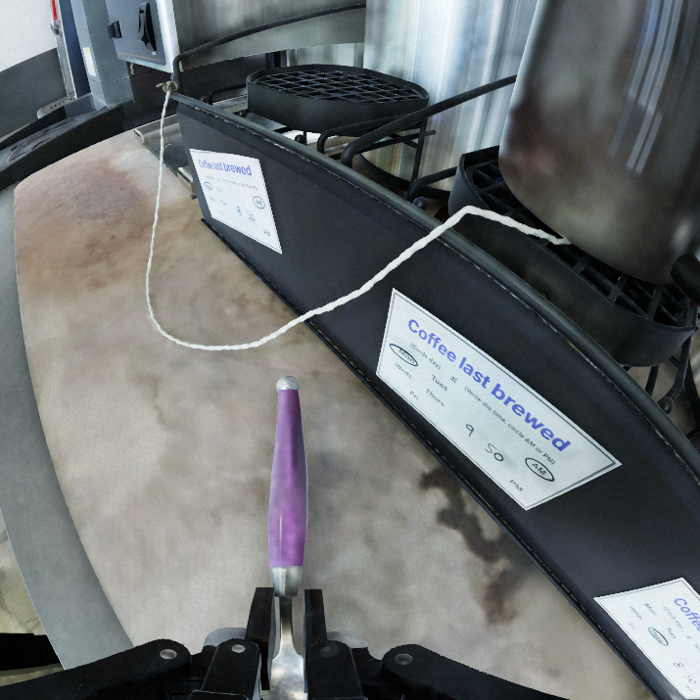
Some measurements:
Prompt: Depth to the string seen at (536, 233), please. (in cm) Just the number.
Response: 9.7

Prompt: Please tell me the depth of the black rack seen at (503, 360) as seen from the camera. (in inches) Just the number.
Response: 4.4

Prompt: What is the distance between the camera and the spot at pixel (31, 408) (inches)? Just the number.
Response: 6.5

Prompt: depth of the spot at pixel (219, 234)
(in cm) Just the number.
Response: 25.7

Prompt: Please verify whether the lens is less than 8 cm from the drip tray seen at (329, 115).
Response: No

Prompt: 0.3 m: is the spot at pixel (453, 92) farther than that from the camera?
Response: No

